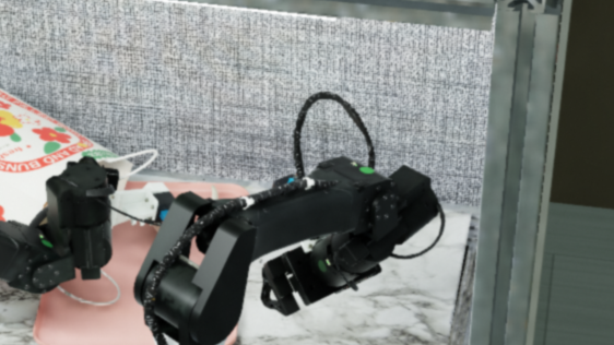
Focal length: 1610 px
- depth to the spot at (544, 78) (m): 1.03
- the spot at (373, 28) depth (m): 2.29
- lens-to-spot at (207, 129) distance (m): 2.44
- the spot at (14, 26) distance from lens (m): 2.41
